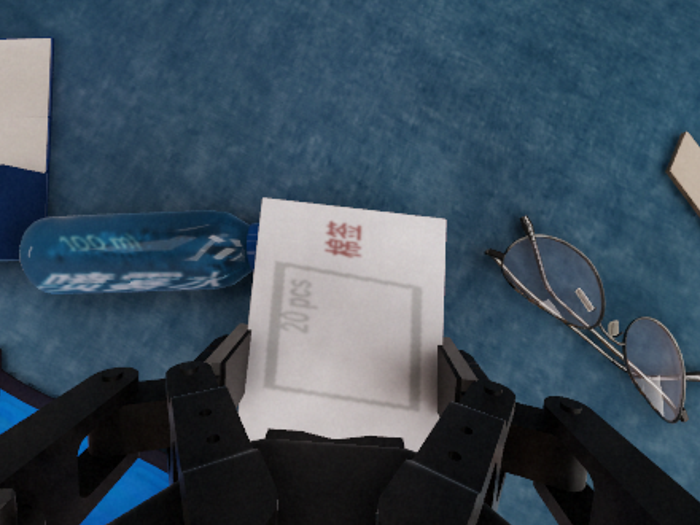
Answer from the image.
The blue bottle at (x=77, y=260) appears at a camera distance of 0.168 m.
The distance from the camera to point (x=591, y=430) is 0.086 m.
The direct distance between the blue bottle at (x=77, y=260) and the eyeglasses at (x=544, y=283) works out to 0.238 m.
